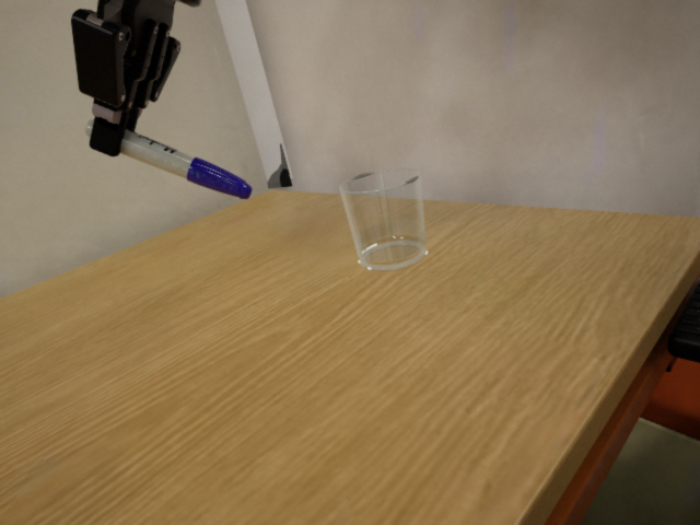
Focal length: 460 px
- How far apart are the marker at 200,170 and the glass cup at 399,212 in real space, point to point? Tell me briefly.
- Estimated: 18.0 centimetres.
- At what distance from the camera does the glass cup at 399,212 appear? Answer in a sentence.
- It's about 42.9 centimetres away.
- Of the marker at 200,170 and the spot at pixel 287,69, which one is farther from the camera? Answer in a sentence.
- The spot at pixel 287,69 is deeper.
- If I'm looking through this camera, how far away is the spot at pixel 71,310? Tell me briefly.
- About 55.8 centimetres.
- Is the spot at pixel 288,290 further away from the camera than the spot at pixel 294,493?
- yes
